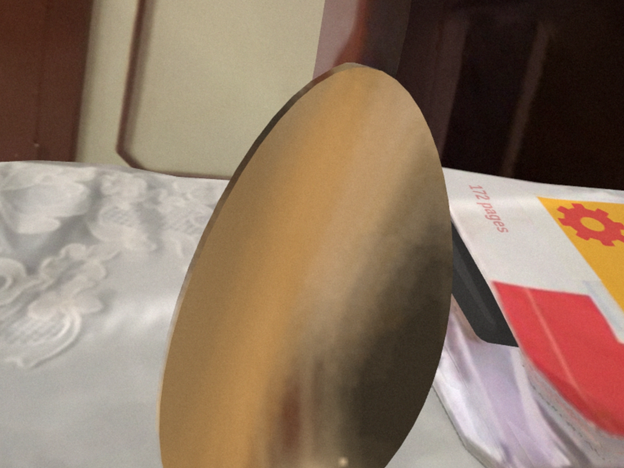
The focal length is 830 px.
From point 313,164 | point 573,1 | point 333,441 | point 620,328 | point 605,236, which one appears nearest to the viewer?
point 313,164

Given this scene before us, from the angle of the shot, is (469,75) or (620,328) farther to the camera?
(469,75)

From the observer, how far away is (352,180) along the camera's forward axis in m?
0.082

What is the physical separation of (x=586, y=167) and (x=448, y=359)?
261 millimetres

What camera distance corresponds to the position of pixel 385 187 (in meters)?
0.084

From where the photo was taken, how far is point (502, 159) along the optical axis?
1.710ft

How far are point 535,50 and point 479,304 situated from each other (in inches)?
8.19

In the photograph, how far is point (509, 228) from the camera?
37.5 centimetres

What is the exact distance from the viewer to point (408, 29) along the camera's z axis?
444 millimetres

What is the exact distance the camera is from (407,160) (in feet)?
0.268

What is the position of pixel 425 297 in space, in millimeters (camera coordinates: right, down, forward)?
(13, 7, 93)

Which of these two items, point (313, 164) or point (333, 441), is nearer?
point (313, 164)

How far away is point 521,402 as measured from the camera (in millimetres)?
312

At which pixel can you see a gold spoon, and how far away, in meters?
(361, 189), 0.084 meters

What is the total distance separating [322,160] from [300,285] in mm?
17

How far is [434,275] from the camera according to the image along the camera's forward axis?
91mm

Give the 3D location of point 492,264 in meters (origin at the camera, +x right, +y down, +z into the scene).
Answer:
(0.075, 0.013, 0.345)
